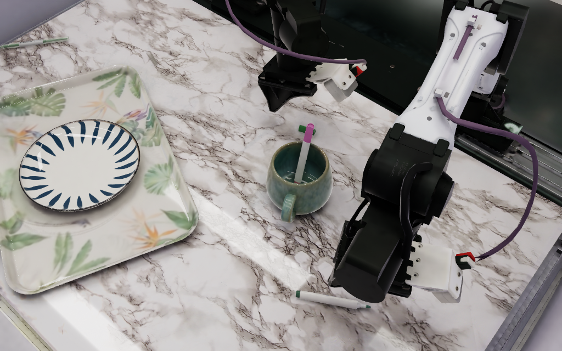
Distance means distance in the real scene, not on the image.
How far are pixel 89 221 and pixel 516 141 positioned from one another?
77.1 cm

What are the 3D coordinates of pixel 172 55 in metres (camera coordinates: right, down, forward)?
(-0.228, -0.254, 1.207)

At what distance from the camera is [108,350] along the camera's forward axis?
81.7 cm

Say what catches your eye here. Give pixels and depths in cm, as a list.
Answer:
- white plate (104, 168): 100.5 cm
- white pen (308, 294): 85.6 cm

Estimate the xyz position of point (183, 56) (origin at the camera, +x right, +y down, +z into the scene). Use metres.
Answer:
(-0.206, -0.251, 1.205)

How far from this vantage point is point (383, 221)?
1.964ft

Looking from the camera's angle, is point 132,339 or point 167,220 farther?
point 167,220

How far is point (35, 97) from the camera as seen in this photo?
3.685ft

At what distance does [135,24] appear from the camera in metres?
1.269

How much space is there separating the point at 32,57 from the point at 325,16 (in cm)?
63.7

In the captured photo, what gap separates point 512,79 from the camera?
1153 mm

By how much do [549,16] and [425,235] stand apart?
676mm

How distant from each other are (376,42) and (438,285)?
0.681 meters

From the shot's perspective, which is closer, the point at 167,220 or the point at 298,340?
the point at 298,340

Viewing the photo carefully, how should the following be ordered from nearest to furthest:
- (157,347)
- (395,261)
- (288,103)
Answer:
(395,261)
(157,347)
(288,103)

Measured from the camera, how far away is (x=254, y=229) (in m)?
0.941

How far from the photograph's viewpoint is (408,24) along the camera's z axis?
4.143 feet

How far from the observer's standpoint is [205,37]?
1243 millimetres
